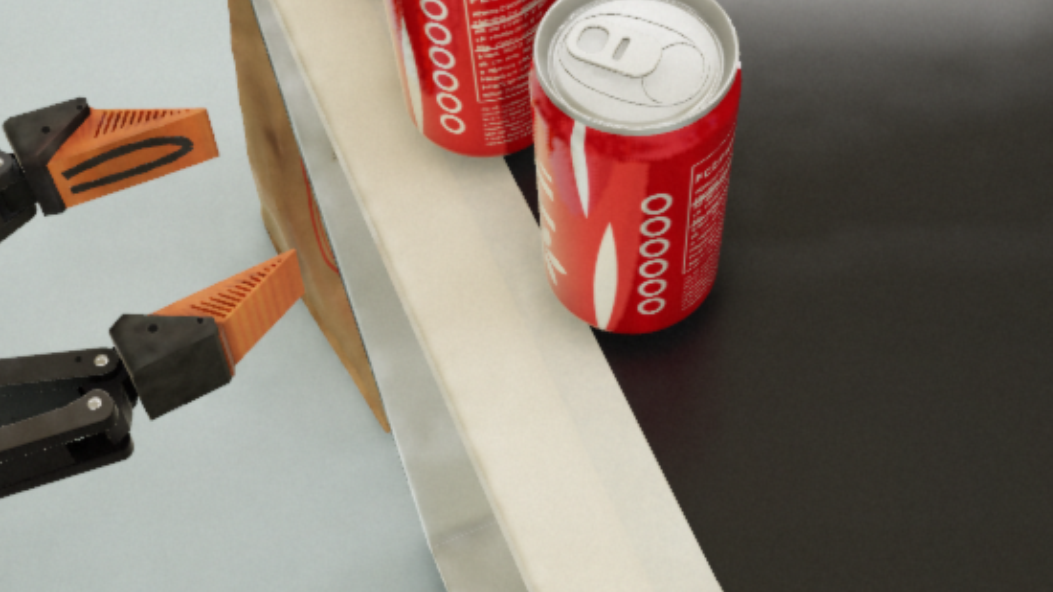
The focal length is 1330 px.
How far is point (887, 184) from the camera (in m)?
0.446
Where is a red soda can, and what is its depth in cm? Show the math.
Position in the image: (615, 45)
Edges: (534, 152), (733, 152)
Apparent span = 733 - 534 = 199 px
Physical span ~ 5.4 cm
Distance = focal length * physical span / apparent span = 1330 * 5.4 / 199 = 36.1 cm
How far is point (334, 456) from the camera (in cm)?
130.6
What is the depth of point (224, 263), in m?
1.406
